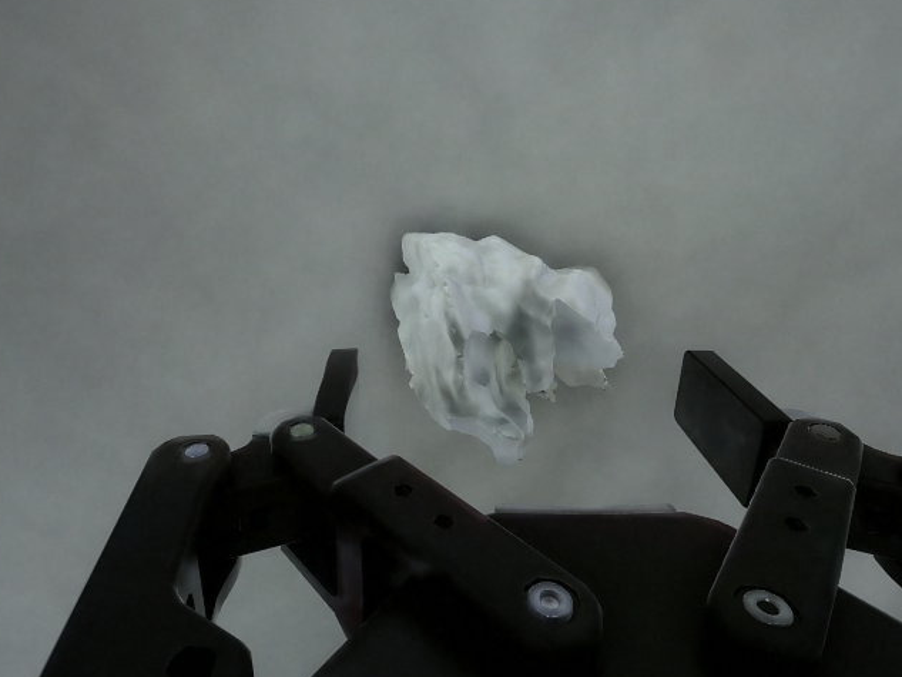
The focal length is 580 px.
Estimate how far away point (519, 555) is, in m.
0.08
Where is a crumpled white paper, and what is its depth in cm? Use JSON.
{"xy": [448, 308], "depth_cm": 13.4}
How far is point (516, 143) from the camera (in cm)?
17.0
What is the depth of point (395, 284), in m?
0.19
